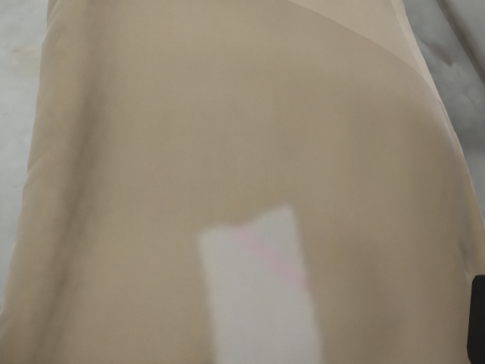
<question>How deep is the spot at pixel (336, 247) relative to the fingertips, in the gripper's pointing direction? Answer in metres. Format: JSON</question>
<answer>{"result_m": 0.012}</answer>
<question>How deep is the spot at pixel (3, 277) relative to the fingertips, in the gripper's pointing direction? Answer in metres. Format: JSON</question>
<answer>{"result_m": 0.070}</answer>
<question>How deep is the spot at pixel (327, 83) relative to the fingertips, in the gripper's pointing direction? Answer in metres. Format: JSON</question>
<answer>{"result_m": 0.031}</answer>
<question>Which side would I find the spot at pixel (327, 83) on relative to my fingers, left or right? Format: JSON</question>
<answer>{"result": "right"}</answer>
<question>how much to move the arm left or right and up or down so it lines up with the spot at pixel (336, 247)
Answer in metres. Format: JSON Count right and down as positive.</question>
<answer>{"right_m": 0.024, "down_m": -0.009}</answer>
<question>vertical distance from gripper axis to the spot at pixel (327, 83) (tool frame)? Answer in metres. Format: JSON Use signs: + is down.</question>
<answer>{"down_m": -0.040}</answer>
